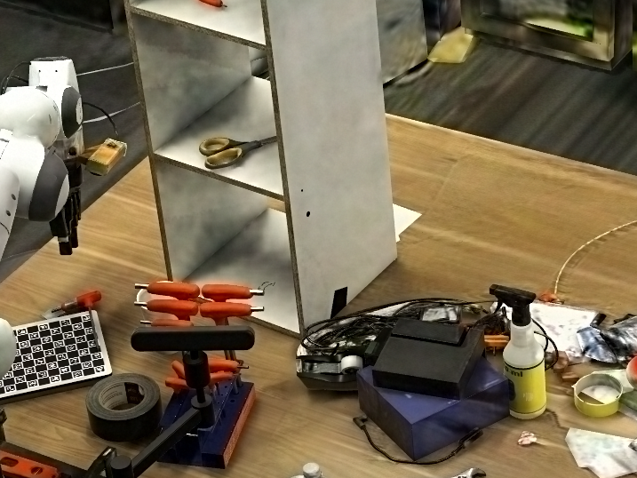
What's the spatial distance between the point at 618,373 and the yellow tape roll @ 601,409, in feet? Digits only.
0.4

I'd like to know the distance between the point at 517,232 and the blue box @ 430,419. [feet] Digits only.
2.1

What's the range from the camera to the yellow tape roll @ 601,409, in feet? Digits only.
12.5

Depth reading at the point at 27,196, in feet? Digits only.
11.6

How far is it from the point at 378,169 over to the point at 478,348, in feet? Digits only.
1.4

